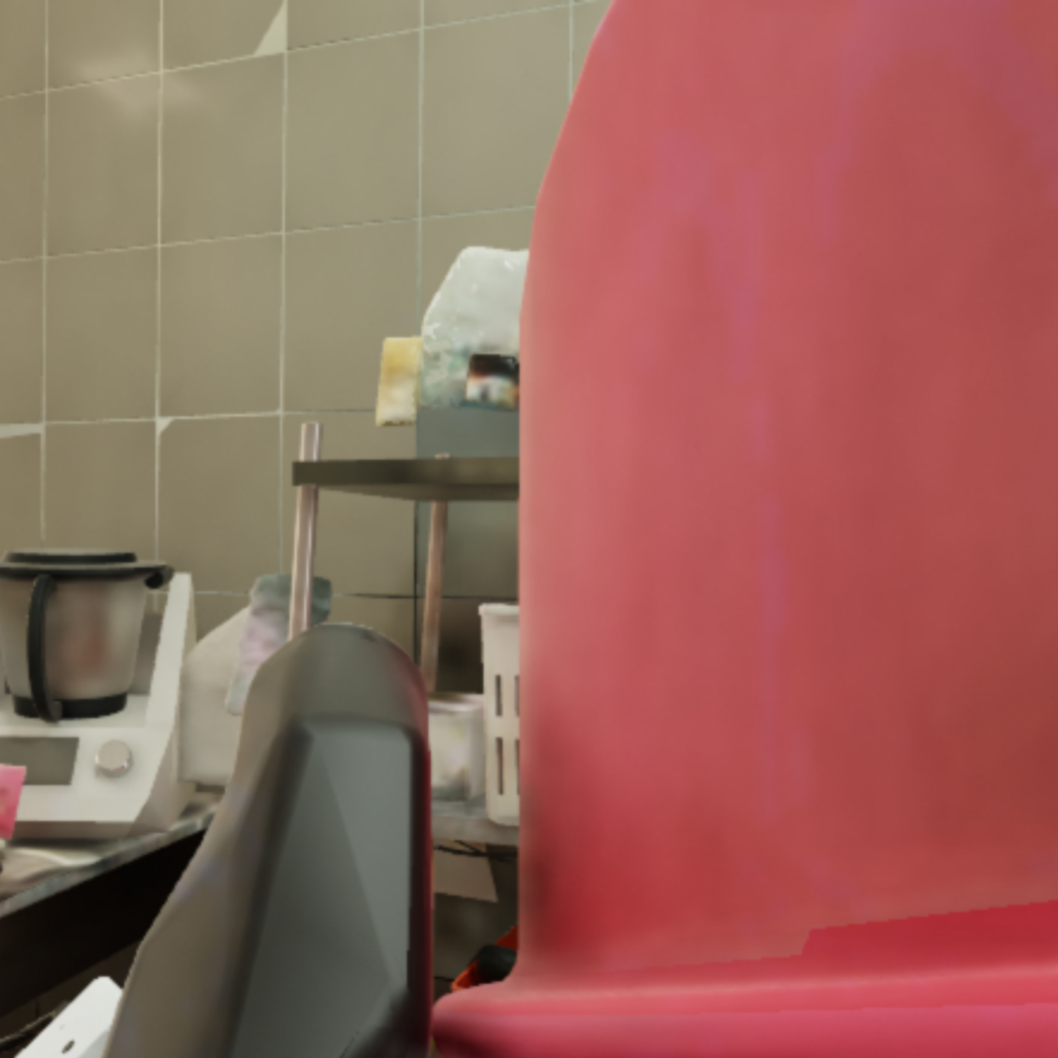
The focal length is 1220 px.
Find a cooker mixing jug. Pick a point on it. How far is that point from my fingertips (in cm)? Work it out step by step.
Where the fingertips would meet: at (504, 669), depth ≈ 10.7 cm
Cooker mixing jug: at (61, 664), depth ≈ 149.0 cm
Ahead = object depth − fingertip depth = 149.0 − 10.7 = 138.3 cm
Right of the fingertips ≈ -42.1 cm
Down from the fingertips ≈ 10.2 cm
Straight-line distance = √(ahead² + right² + down²) = √(138.3² + (-42.1)² + 10.2²) = 144.9 cm
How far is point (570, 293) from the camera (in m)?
0.080
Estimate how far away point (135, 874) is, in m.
1.451
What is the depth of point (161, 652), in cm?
153.5
